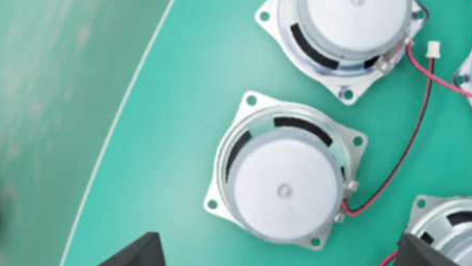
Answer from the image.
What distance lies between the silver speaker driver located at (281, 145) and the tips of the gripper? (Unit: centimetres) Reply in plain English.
Measured from the fingertips, the silver speaker driver located at (281, 145) is 5.4 centimetres away.

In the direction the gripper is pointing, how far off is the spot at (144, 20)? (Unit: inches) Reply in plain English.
Counting only the direction the gripper points, the spot at (144, 20) is ahead of the jaw tips by 4.2 inches.

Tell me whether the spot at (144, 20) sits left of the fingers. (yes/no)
Yes

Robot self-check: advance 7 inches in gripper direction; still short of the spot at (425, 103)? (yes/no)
No

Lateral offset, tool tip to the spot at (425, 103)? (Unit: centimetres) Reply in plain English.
The lateral offset of the spot at (425, 103) from the gripper fingertips is 6.6 centimetres right.

